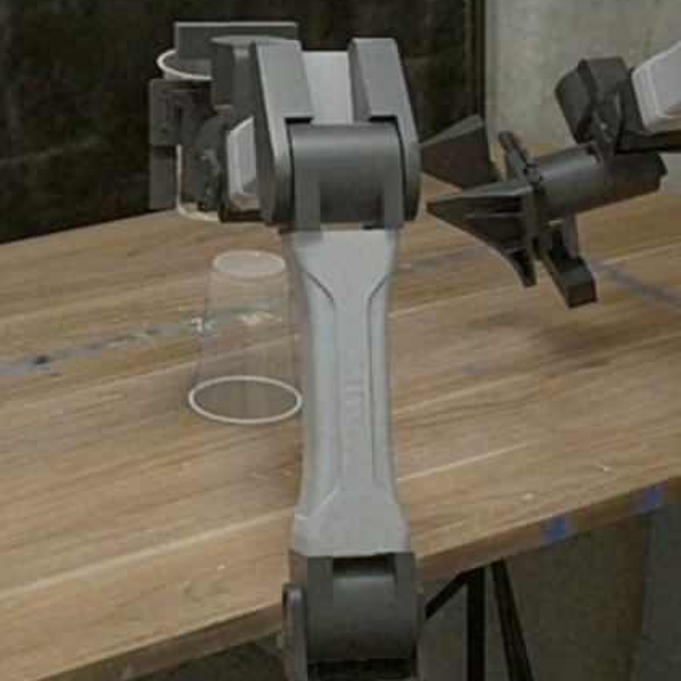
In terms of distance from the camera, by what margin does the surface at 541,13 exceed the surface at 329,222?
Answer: ~1.27 m.
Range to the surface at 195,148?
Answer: ~1.93 m.
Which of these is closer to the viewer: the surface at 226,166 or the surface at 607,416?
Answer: The surface at 226,166.
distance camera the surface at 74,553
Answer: ~1.86 m.
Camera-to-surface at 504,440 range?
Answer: ~2.08 m.
